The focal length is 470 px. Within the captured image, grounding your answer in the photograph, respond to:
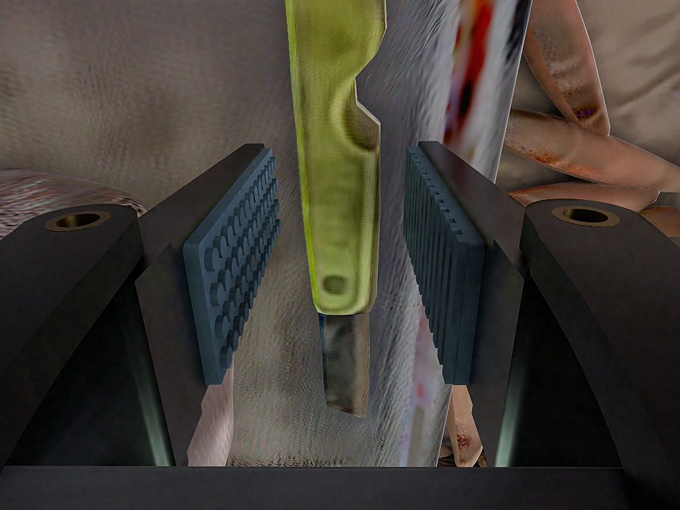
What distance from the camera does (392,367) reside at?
17.7 centimetres

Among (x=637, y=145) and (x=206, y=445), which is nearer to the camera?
(x=206, y=445)

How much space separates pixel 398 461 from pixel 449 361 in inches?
6.64

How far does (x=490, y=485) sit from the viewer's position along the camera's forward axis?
24mm

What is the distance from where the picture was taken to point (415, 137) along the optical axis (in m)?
0.126

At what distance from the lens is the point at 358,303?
0.459 ft

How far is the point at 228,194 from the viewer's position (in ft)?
0.251

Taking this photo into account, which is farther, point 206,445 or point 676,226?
point 676,226

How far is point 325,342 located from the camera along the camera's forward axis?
0.508 feet

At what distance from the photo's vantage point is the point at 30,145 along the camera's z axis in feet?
0.424

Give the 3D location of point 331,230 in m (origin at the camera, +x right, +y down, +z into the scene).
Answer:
(-0.002, -0.007, 0.125)

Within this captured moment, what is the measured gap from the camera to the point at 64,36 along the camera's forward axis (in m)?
0.113

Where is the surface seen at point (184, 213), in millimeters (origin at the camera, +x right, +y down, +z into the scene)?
(-22, -6, 65)

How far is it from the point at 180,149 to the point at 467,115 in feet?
0.256

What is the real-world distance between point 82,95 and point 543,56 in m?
0.168

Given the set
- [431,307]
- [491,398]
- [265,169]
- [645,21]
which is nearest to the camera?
[491,398]

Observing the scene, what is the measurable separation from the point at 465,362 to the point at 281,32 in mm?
89

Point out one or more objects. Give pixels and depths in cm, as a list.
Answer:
- slim sweet potato [593,165]: 21.2 cm
- small green handled knife [349,163]: 11.4 cm
